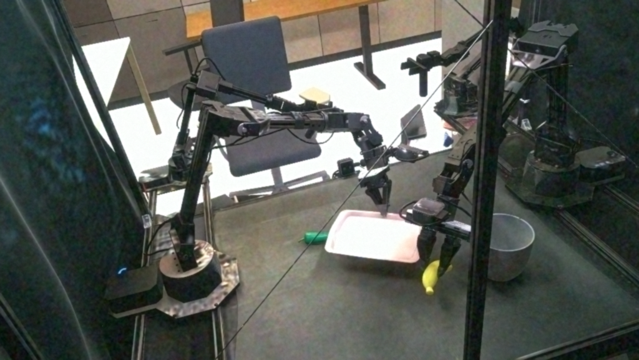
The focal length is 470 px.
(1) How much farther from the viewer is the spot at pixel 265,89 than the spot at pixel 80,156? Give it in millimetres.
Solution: 1506
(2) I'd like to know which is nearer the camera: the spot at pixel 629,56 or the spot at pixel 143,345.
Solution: spot at pixel 143,345
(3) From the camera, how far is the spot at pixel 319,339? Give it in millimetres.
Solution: 953
